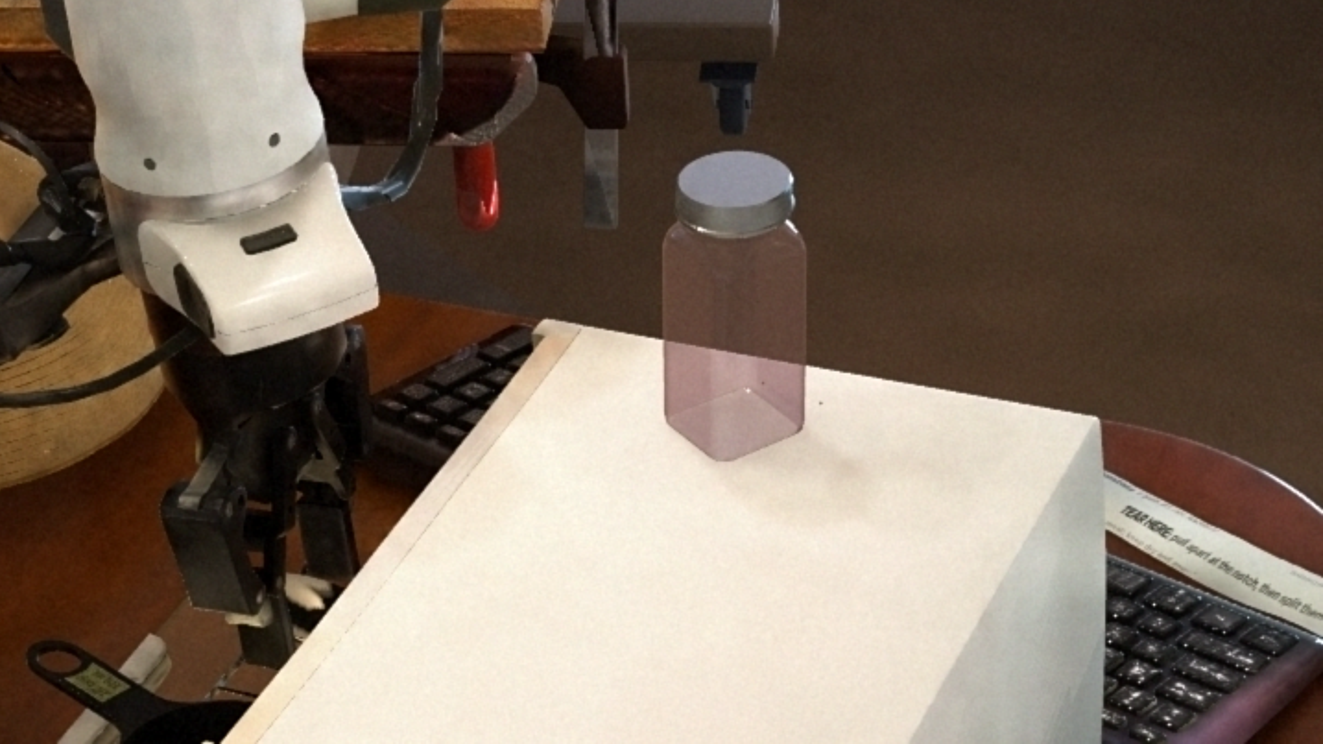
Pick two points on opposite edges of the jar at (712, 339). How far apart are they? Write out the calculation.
Physical size ≈ 5.4 cm
Edge pixels: (662, 339), (805, 339)
Apparent size = 805 − 662 = 143 px
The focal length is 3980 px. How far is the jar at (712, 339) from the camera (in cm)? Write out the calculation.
Depth = focal length × physical size ÷ apparent size = 3980 × 5.4 ÷ 143 = 150.3 cm
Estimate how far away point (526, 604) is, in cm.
140.9
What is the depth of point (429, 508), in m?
1.465
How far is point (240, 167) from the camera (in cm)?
148.1
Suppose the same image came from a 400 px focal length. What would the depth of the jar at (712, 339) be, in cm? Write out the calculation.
Depth = focal length × physical size ÷ apparent size = 400 × 5.4 ÷ 143 = 15.1 cm
